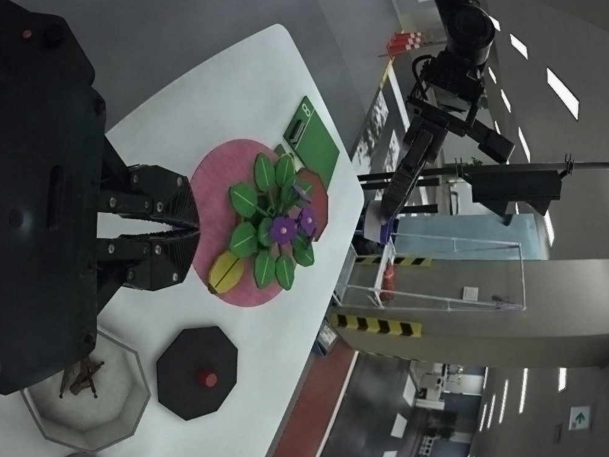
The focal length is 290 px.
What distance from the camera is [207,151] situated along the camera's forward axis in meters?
0.407

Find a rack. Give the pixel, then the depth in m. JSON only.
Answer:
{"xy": [377, 286], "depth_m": 2.042}

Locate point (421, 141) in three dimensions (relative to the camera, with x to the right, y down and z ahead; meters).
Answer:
(0.155, -0.115, 0.345)

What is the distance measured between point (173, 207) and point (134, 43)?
1320mm

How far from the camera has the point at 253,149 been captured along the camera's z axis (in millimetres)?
325

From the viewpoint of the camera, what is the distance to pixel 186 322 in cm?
36.9

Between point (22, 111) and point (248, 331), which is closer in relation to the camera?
point (22, 111)

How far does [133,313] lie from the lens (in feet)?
0.989

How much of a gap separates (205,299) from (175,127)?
0.831ft

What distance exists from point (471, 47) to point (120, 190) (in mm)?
444

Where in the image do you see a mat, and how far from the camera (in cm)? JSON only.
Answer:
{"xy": [306, 144], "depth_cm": 62.2}

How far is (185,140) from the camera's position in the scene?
0.373 meters

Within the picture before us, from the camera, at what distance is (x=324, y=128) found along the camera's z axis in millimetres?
692

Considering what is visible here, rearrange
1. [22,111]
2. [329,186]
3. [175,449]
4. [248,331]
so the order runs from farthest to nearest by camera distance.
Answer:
1. [329,186]
2. [248,331]
3. [175,449]
4. [22,111]

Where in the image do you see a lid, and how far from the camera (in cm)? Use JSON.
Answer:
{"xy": [199, 373], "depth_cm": 36.1}

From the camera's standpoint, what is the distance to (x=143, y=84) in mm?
1001

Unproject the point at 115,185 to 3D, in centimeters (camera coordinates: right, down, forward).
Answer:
(-7.8, -1.8, 9.9)

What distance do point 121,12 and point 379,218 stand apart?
1401mm

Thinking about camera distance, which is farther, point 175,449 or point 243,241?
point 175,449

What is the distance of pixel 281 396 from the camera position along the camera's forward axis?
0.538 m

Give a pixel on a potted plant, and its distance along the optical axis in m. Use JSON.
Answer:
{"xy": [254, 216], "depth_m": 0.309}
